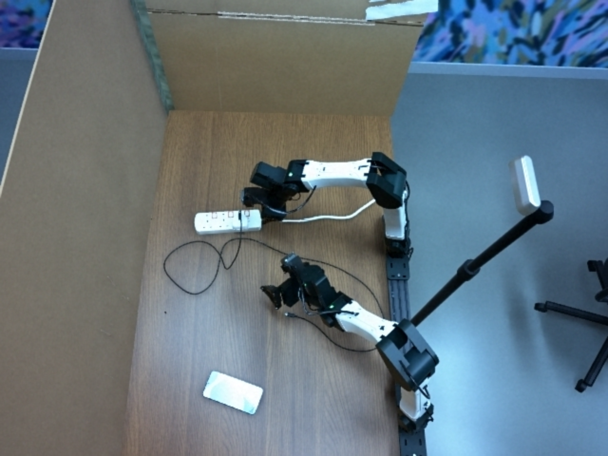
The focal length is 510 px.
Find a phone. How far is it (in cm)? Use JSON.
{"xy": [234, 388], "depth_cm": 144.0}
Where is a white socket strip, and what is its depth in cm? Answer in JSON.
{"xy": [215, 221], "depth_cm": 163.2}
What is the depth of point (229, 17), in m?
1.46
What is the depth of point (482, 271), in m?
2.44
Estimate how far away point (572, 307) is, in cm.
238.9
